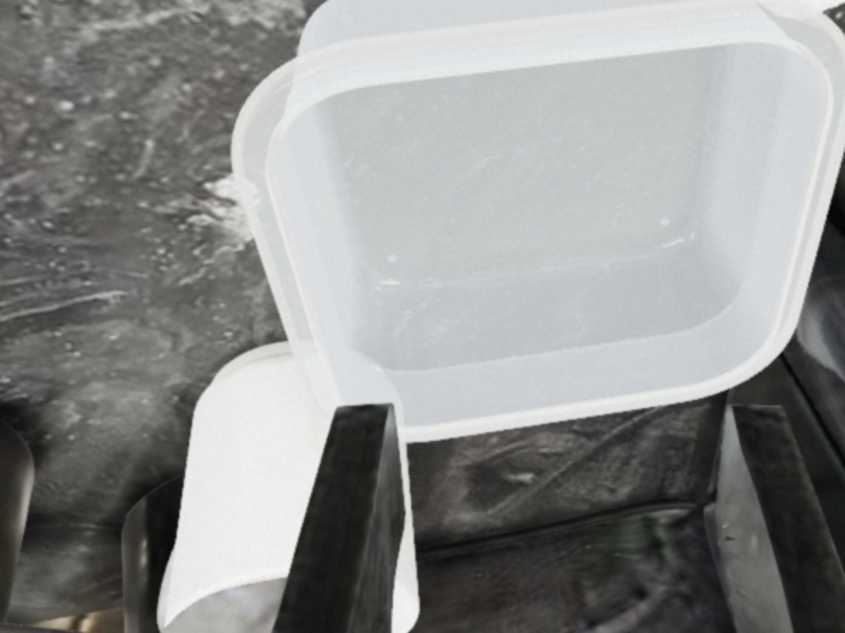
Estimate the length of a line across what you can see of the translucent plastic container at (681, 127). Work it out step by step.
Actual span ≈ 14.7 cm
Opposite edges: (251, 229), (839, 166)
Span in the image = √((839 - 251)² + (229 - 166)²) = 591 px
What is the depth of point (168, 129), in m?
0.27
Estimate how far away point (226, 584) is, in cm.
26.7
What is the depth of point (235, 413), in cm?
31.0
